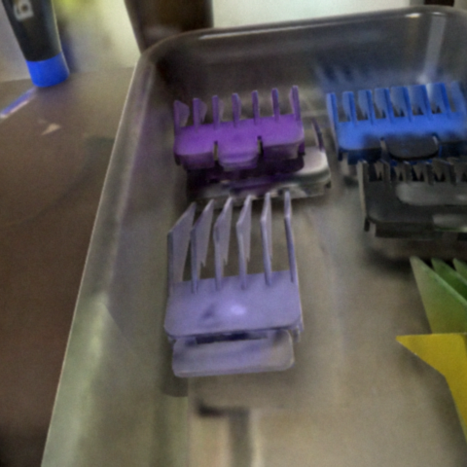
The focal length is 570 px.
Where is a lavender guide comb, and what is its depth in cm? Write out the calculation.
Position in the image: (238, 310)
Edges: (167, 291), (297, 278)
Apparent size = sqrt((297 - 167)^2 + (291 - 278)^2) = 131 px
Real size: about 3.6 cm
Distance = focal length * real size / apparent size = 570 * 3.6 / 131 = 15.7 cm
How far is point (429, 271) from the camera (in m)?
0.156
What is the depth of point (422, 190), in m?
0.186
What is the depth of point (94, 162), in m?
0.268
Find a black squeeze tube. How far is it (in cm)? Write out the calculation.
Position in the image: (30, 34)
Edges: (13, 32), (56, 24)
Apparent size = sqrt((56 - 13)^2 + (32 - 24)^2) = 44 px
Real size: about 2.4 cm
Distance = focal length * real size / apparent size = 570 * 2.4 / 44 = 31.1 cm
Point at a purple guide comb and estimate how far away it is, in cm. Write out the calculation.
Position in the image: (279, 139)
Edges: (174, 139), (302, 123)
Apparent size = sqrt((302 - 174)^2 + (139 - 123)^2) = 129 px
Real size: about 4.9 cm
Distance = focal length * real size / apparent size = 570 * 4.9 / 129 = 21.7 cm
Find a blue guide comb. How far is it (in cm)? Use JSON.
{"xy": [415, 130], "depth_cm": 21.3}
